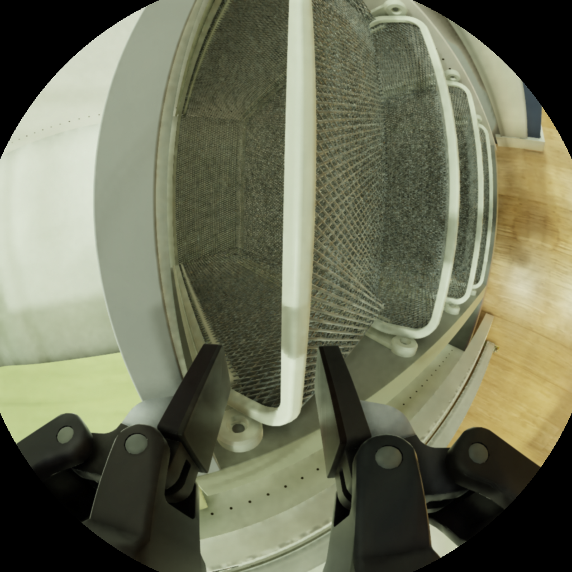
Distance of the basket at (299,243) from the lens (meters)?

Roughly 0.072 metres.

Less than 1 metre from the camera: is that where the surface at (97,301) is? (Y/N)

Y.

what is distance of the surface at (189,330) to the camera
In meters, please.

Roughly 0.220 metres.

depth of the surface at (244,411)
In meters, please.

Roughly 0.122 metres.

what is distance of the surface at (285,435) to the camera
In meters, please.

Roughly 0.119 metres.

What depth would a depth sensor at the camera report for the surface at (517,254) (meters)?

Roughly 0.399 metres.

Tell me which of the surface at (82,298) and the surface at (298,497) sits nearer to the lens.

The surface at (298,497).

